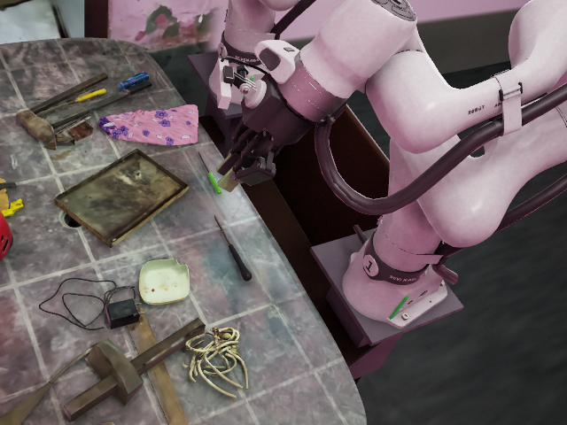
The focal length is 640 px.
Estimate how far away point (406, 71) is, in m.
0.802
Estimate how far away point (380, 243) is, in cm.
115.8
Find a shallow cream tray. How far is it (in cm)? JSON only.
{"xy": [157, 278], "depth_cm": 121.0}
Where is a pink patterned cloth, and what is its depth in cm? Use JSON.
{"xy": [153, 129], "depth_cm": 145.2}
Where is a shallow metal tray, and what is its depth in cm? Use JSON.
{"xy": [104, 198], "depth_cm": 130.8}
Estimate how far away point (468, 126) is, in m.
0.824
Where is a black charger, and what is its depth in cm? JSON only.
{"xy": [126, 312], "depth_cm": 111.4}
